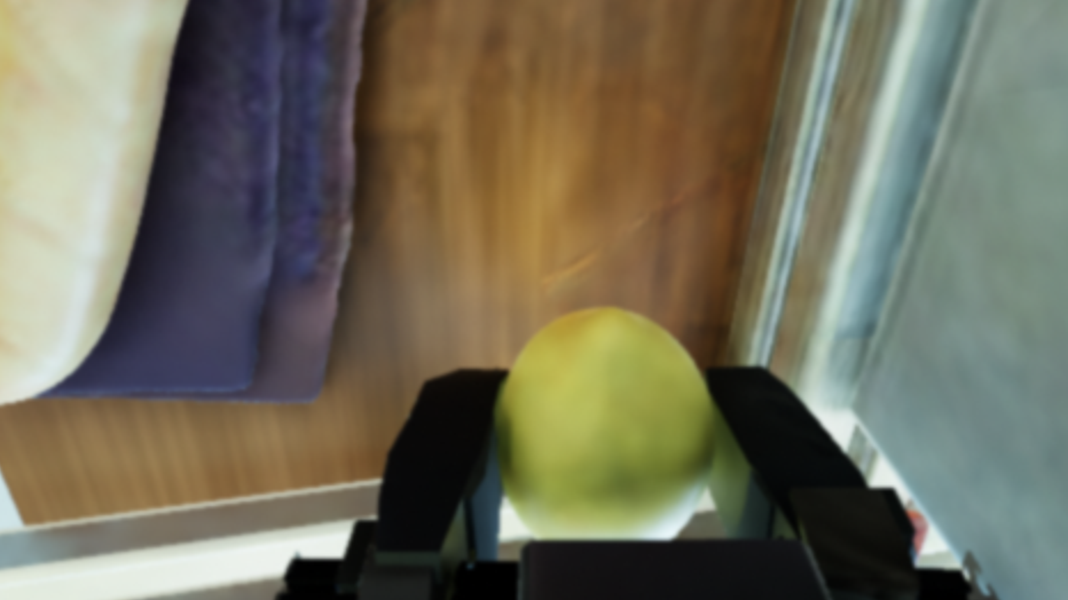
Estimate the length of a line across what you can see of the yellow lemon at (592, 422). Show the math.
Physical size ≈ 3.8 cm
Endpoints: (497, 424), (714, 421)
Size in pixels = √((714 − 497)² + (424 − 421)²) = 217 px
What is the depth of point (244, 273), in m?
0.14
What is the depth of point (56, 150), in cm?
10.2
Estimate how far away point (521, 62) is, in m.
0.15
